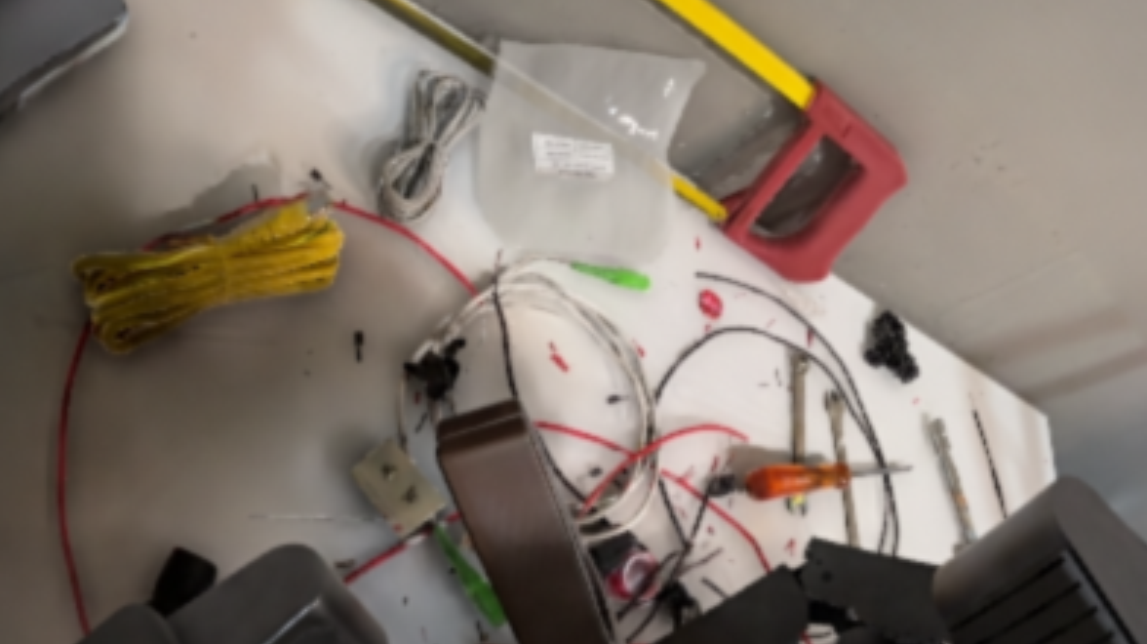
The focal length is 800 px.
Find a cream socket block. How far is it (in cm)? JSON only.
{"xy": [390, 493], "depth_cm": 32.3}
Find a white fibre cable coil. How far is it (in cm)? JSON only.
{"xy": [569, 297], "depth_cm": 46.1}
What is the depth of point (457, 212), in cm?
44.2
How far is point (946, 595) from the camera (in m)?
0.092
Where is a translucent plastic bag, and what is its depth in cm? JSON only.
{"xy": [598, 115], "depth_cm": 51.2}
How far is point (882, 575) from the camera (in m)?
0.193
